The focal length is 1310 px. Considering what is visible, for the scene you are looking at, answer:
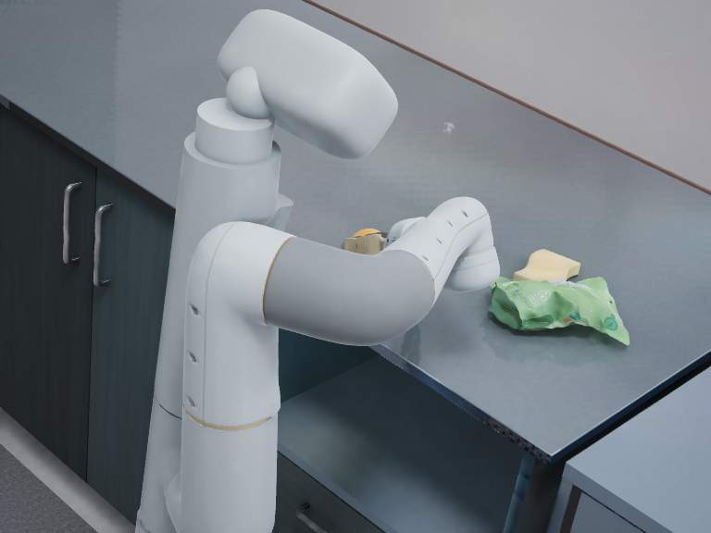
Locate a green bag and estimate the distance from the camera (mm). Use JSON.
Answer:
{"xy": [530, 309], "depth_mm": 1934}

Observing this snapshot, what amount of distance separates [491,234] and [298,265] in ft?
1.37

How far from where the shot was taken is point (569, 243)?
222.3 centimetres

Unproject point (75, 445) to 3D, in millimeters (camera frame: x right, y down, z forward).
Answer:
(-572, 366, 2668)

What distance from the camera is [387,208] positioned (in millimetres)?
2244

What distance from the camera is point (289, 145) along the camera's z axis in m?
2.40

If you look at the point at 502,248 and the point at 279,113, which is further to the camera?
the point at 502,248

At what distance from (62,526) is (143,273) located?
0.70m

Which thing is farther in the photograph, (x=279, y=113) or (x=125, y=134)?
(x=125, y=134)

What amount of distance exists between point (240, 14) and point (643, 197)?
3.421 feet

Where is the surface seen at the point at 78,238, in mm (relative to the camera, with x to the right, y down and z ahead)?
(-513, -52, 2420)

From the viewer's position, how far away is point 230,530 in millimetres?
1580

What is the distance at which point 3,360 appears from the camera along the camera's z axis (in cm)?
277.7

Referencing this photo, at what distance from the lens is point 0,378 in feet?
9.23

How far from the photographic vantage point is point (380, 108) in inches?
59.29

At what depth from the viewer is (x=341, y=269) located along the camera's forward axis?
1.38 metres

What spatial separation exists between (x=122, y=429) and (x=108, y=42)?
80.2cm

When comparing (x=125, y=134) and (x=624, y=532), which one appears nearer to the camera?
(x=624, y=532)
